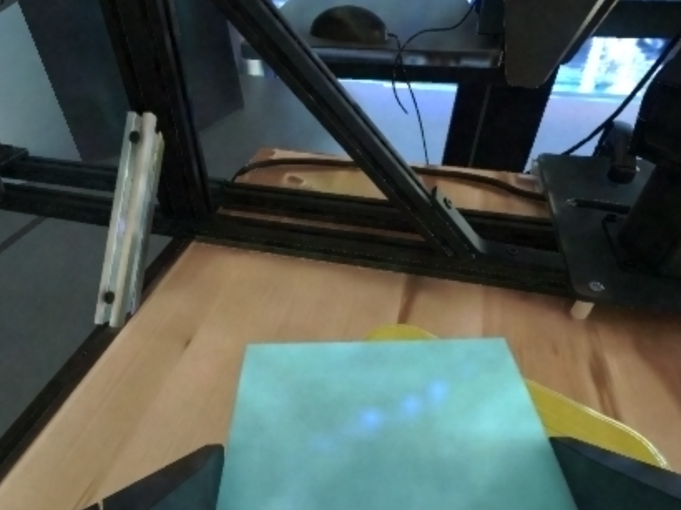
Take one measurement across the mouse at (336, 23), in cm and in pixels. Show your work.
Actual size ≈ 10.5 cm
Edge pixels: (311, 23), (384, 23)
Apparent size = 384 − 311 = 73 px
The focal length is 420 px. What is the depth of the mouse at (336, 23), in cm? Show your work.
Depth = focal length × actual size / apparent size = 420 × 10.5 / 73 = 60.4 cm
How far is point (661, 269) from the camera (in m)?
0.277
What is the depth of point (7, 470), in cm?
22.1
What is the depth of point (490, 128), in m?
0.629
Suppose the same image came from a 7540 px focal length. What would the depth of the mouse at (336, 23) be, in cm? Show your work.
Depth = focal length × actual size / apparent size = 7540 × 10.5 / 73 = 1084.5 cm
